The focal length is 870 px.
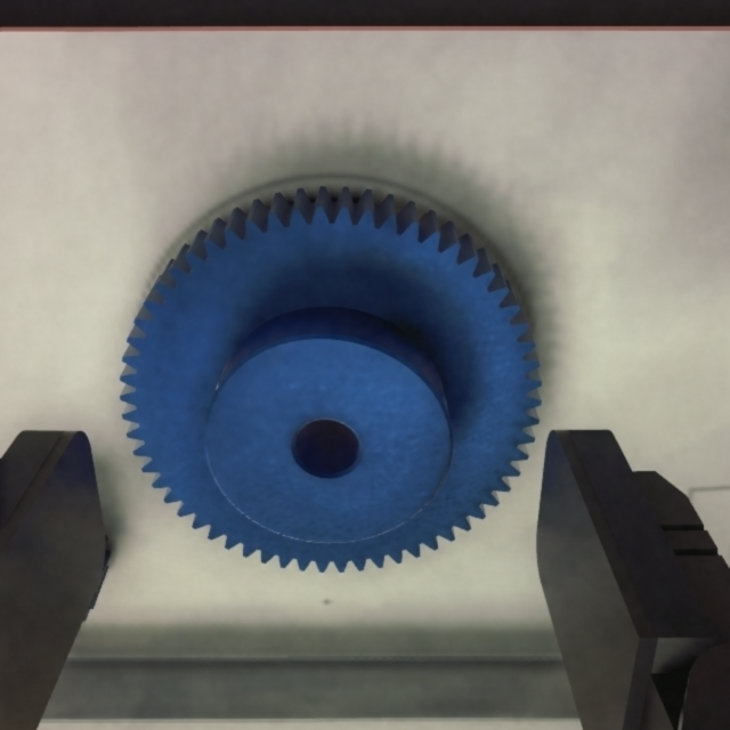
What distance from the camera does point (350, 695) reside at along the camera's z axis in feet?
0.516

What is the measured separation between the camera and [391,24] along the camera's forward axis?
0.121 meters

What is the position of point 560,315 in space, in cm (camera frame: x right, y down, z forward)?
(3.0, -0.8, 13.3)

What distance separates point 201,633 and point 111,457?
40 mm

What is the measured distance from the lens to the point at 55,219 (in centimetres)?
12.6

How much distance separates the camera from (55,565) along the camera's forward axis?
96mm

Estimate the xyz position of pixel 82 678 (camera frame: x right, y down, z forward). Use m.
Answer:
(-0.052, 0.058, 0.161)

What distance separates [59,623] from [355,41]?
0.265 ft

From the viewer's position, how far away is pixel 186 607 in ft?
0.522

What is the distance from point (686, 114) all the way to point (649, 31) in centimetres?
1.3

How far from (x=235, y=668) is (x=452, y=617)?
4.2cm

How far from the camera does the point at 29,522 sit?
0.292 feet

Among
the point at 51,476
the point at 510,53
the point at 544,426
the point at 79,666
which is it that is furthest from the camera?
the point at 79,666

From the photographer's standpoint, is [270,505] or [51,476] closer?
[51,476]

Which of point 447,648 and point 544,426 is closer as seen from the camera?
point 544,426

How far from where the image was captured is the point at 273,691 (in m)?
0.158

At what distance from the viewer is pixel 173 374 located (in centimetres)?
12.6
